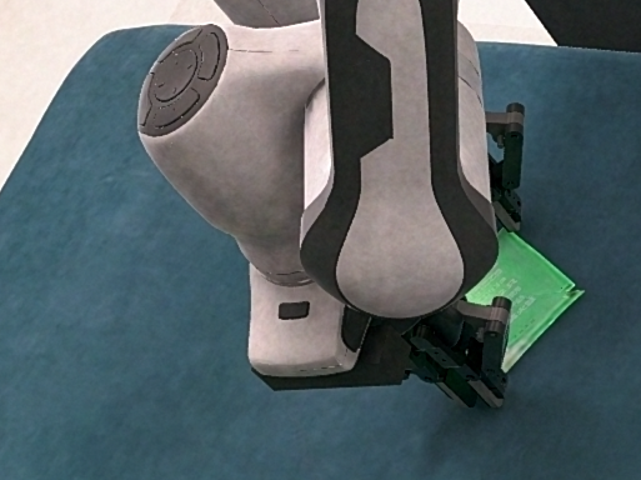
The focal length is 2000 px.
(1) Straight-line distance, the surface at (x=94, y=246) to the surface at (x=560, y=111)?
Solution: approx. 41 cm
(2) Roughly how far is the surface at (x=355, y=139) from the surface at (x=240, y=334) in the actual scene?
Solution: approx. 54 cm
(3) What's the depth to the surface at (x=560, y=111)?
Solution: approx. 141 cm
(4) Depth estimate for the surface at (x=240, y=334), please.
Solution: approx. 146 cm
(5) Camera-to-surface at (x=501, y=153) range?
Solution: approx. 141 cm
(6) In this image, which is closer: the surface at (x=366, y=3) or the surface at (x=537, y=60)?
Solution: the surface at (x=366, y=3)
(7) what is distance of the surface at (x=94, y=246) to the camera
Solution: approx. 160 cm
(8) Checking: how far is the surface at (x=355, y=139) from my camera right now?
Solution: approx. 94 cm
